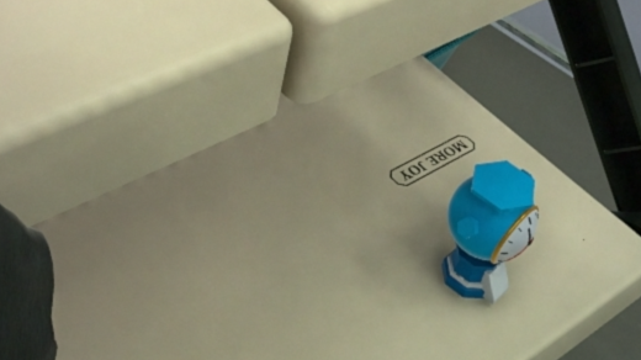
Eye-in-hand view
<question>What depth does the camera see the blue toy seen at 488,205 at?</question>
<answer>361 millimetres from the camera.</answer>
<question>Robot hand: nearer to point 499,181 or to point 600,58?</question>
<answer>That's point 499,181.</answer>
<question>Determine the lateral and vertical displacement of the end effector required to align it with the blue toy seen at 488,205 in the tool frame.</question>
<answer>33 millimetres to the right and 132 millimetres down should do it.</answer>
<question>Need the left-right offset of point 316,327 wrt the fingertips.</question>
<answer>It comes to 23 millimetres to the left.</answer>
<question>Before grasping, in my camera's picture, do I need to go up or down to point straight at point 316,327?</question>
<answer>Needs to go down.</answer>
